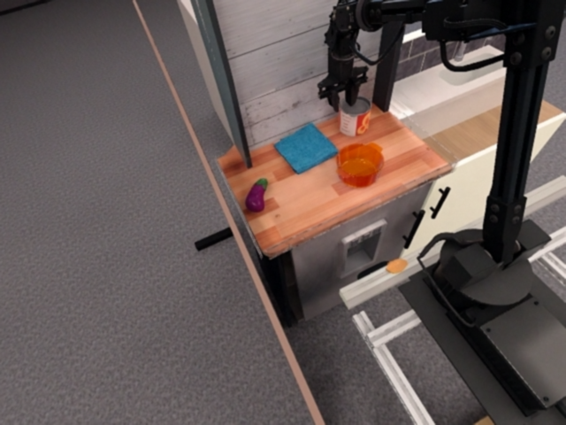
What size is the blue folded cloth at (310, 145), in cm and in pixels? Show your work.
True size ~ 10.2 cm
Opposite edges: (286, 160), (326, 137)
Apparent size = sqrt((326 - 286)**2 + (160 - 137)**2) = 46 px
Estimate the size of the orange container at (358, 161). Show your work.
True size ~ 8.9 cm
Opposite edges: (337, 165), (383, 165)
Apparent size = 383 - 337 = 46 px
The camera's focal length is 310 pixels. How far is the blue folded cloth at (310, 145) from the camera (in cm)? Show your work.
Distance = focal length * true size / apparent size = 310 * 10.2 / 46 = 68.7 cm
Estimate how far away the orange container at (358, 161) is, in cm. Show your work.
Distance = focal length * true size / apparent size = 310 * 8.9 / 46 = 60.0 cm
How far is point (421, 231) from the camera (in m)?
0.968
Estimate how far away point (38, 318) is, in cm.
115.3
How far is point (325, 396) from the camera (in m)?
0.909
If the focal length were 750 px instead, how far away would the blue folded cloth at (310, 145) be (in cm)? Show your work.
Distance = focal length * true size / apparent size = 750 * 10.2 / 46 = 166.3 cm
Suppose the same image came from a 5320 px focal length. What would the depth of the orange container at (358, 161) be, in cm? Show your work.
Distance = focal length * true size / apparent size = 5320 * 8.9 / 46 = 1029.3 cm
